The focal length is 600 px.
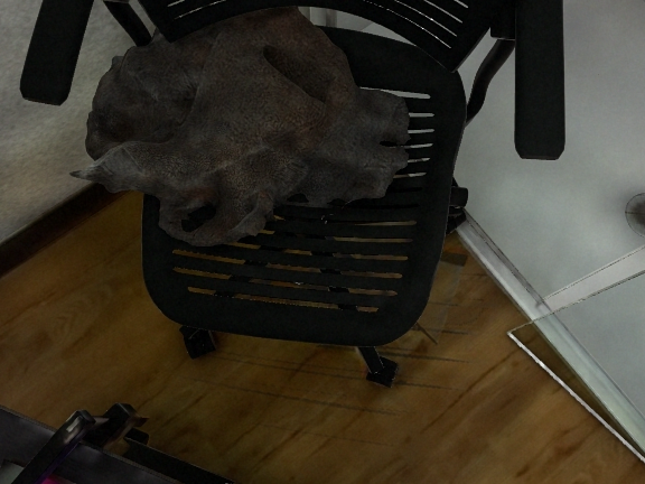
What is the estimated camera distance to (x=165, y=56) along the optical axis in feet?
2.74

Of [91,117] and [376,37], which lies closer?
[91,117]

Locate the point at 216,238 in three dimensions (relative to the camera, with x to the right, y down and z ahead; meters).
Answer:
(-0.143, -0.005, 0.805)

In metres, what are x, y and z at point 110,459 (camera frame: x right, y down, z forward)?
(-0.181, 0.186, 0.509)

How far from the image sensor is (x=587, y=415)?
1221 mm

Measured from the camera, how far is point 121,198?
1.35m

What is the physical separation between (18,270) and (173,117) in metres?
0.71

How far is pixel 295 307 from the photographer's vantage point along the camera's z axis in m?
0.80

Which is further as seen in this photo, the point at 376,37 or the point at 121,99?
the point at 376,37

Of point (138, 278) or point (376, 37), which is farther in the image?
point (138, 278)

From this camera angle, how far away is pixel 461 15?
730 mm

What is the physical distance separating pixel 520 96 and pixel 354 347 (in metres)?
0.74

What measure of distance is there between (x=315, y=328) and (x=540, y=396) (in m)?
0.67

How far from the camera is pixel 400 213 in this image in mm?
833

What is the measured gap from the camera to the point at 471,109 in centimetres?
91.3

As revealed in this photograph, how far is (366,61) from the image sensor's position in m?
0.90

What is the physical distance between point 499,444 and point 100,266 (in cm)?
92.2
